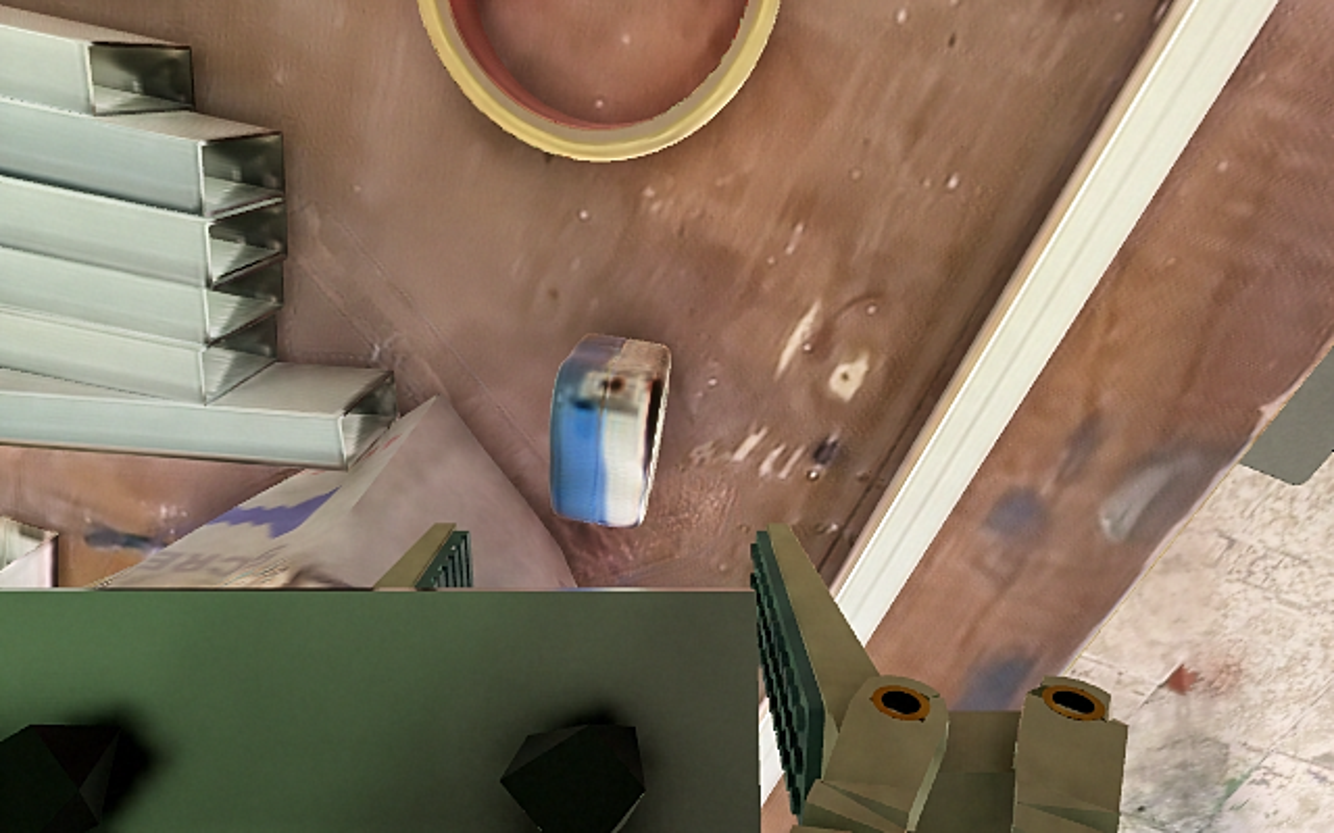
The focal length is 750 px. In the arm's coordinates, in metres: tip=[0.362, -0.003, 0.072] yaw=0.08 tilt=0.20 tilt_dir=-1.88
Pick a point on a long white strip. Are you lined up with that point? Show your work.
Long white strip: at (1201, 48)
Spot straight below the gripper: (641, 443)
Error right in the picture ≈ 0.140 m
Error up in the picture ≈ 0.093 m
Picture right, in the arm's axes = (cos(yaw), sin(yaw)) = (cos(0.08), sin(0.08)) = (0.997, 0.080)
Picture up, in the arm's axes = (-sin(yaw), cos(yaw)) = (-0.080, 0.997)
Move = error right × picture right + error up × picture up = 0.140 × (0.997, 0.080) + 0.093 × (-0.080, 0.997) = (0.132, 0.104) m
Target = tip + move = (0.362, -0.003) + (0.132, 0.104) = (0.494, 0.101) m
Distance to move = √(0.132² + 0.104²) = 0.168 m
Lined up (within 0.02 m)? 0.168 ≥ 0.02, so no
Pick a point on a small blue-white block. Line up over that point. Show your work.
Small blue-white block: at (603, 380)
Spot straight below the gripper: (641, 443)
Error right in the picture ≈ -0.011 m
Error up in the picture ≈ 0.016 m
Picture right, in the arm's axes = (cos(yaw), sin(yaw)) = (cos(0.08), sin(0.08)) = (0.997, 0.080)
Picture up, in the arm's axes = (-sin(yaw), cos(yaw)) = (-0.080, 0.997)
Move = error right × picture right + error up × picture up = -0.011 × (0.997, 0.080) + 0.016 × (-0.080, 0.997) = (-0.012, 0.015) m
Target = tip + move = (0.362, -0.003) + (-0.012, 0.015) = (0.350, 0.012) m
Distance to move = √((-0.012)² + 0.015²) = 0.019 m
Lined up to begin with (within 0.02 m)? 0.019 < 0.02, so yes
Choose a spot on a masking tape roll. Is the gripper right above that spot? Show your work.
Masking tape roll: at (534, 123)
Spot straight below the gripper: (641, 443)
Error right in the picture ≈ -0.031 m
Error up in the picture ≈ 0.076 m
Picture right, in the arm's axes = (cos(yaw), sin(yaw)) = (cos(0.08), sin(0.08)) = (0.997, 0.080)
Picture up, in the arm's axes = (-sin(yaw), cos(yaw)) = (-0.080, 0.997)
Move = error right × picture right + error up × picture up = -0.031 × (0.997, 0.080) + 0.076 × (-0.080, 0.997) = (-0.037, 0.073) m
Target = tip + move = (0.362, -0.003) + (-0.037, 0.073) = (0.325, 0.070) m
Distance to move = √((-0.037)² + 0.073²) = 0.082 m
Lined up (within 0.02 m)? 0.082 ≥ 0.02, so no
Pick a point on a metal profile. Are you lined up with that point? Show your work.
Metal profile: at (132, 298)
Spot straight below the gripper: (641, 443)
Error right in the picture ≈ -0.146 m
Error up in the picture ≈ 0.031 m
Picture right, in the arm's axes = (cos(yaw), sin(yaw)) = (cos(0.08), sin(0.08)) = (0.997, 0.080)
Picture up, in the arm's axes = (-sin(yaw), cos(yaw)) = (-0.080, 0.997)
Move = error right × picture right + error up × picture up = -0.146 × (0.997, 0.080) + 0.031 × (-0.080, 0.997) = (-0.148, 0.019) m
Target = tip + move = (0.362, -0.003) + (-0.148, 0.019) = (0.214, 0.016) m
Distance to move = √((-0.148)² + 0.019²) = 0.149 m
Lined up (within 0.02 m)? 0.149 ≥ 0.02, so no
